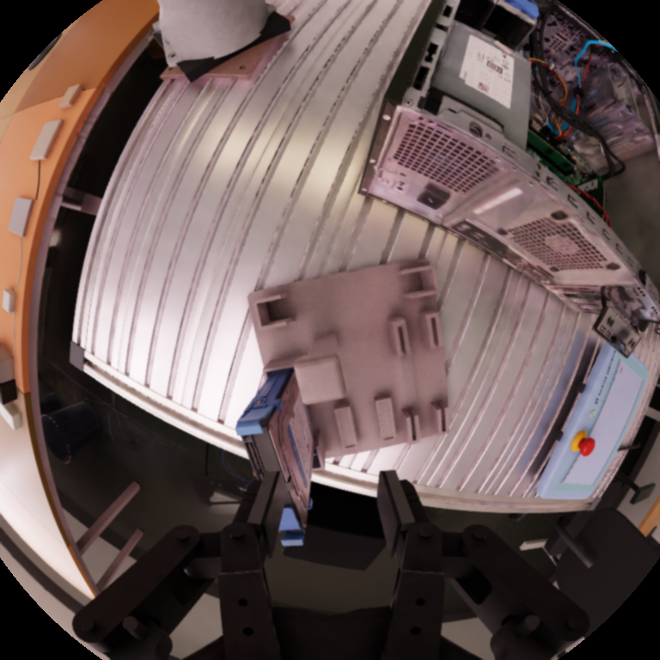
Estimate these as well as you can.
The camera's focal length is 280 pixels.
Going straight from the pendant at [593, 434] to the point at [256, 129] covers 67.9 cm.
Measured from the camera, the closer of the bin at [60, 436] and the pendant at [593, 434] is the pendant.
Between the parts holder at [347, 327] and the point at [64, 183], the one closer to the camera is the parts holder at [347, 327].
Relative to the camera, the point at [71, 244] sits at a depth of 100.8 cm.
